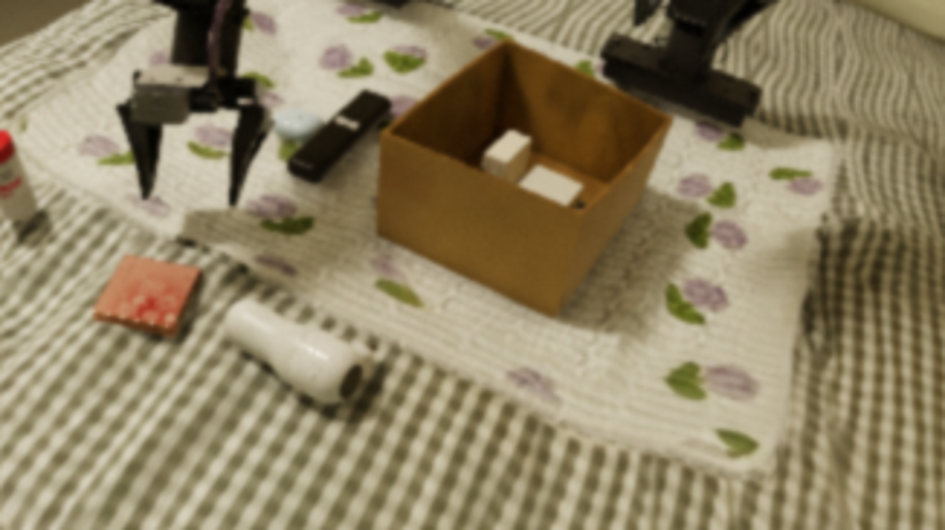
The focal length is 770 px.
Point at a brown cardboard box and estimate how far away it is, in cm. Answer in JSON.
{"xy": [552, 262], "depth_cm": 60.6}
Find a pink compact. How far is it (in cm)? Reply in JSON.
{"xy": [128, 296], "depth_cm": 53.4}
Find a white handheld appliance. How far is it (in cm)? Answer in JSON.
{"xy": [259, 328], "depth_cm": 50.9}
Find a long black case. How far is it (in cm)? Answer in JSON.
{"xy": [337, 131], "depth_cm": 76.2}
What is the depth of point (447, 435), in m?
0.514
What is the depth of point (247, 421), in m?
0.491
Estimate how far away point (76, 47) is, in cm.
75.9
